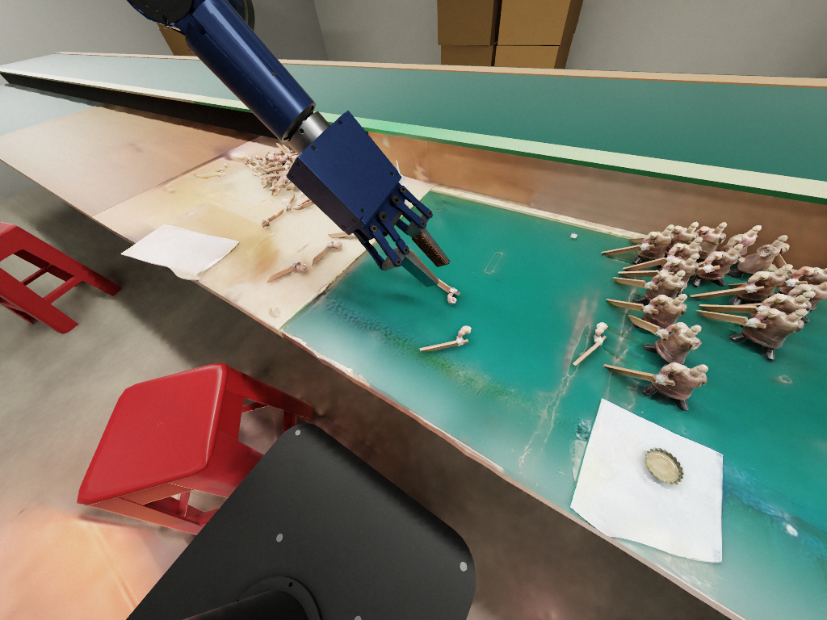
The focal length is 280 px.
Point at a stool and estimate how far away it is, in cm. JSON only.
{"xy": [175, 432], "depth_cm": 60.0}
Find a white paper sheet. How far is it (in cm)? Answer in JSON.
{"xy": [643, 511], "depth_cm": 23.0}
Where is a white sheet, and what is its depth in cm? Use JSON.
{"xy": [181, 257], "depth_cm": 50.4}
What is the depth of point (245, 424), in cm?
106.0
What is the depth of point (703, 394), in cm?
28.4
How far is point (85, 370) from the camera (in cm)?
128.3
